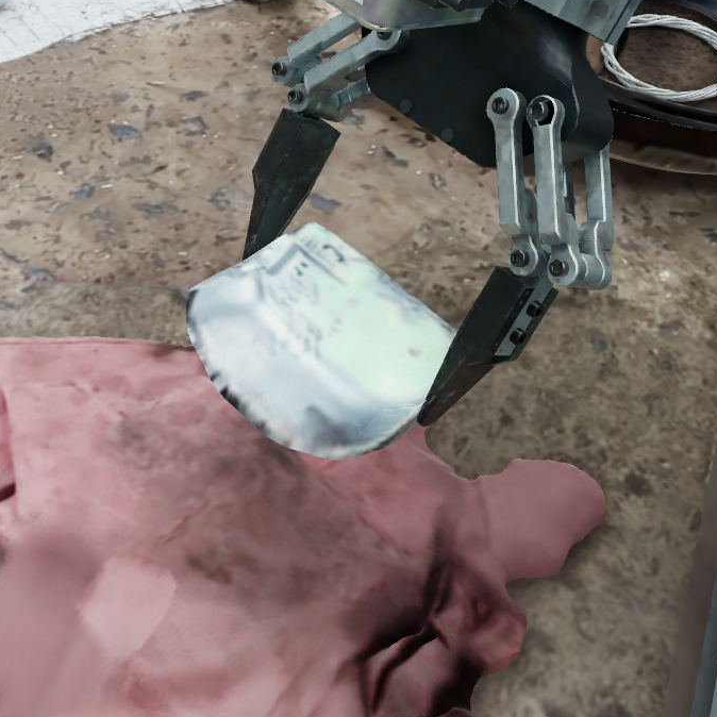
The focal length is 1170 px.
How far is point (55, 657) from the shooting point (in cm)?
40.4

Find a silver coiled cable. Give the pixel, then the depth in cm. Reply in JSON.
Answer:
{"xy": [667, 95], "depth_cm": 67.4}

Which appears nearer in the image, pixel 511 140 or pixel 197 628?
pixel 511 140

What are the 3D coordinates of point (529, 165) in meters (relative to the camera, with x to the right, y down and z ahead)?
(0.052, -0.059, 0.360)

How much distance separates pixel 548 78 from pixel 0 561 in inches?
10.28

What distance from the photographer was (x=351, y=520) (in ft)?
1.477

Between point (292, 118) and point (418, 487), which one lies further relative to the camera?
point (418, 487)

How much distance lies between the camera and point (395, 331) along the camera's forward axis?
15.46 inches

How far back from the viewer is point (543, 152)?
0.336 meters

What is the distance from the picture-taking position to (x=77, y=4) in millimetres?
688

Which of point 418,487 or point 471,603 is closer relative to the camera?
point 471,603

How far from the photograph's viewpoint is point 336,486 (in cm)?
45.9

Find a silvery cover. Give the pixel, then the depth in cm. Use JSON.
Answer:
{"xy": [352, 327], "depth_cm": 39.2}

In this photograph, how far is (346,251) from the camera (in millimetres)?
417

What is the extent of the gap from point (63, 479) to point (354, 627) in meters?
0.131

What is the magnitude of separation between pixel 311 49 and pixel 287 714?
0.720 ft

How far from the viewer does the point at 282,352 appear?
0.384 meters

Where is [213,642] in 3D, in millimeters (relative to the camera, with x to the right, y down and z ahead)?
(-50, 97, 405)
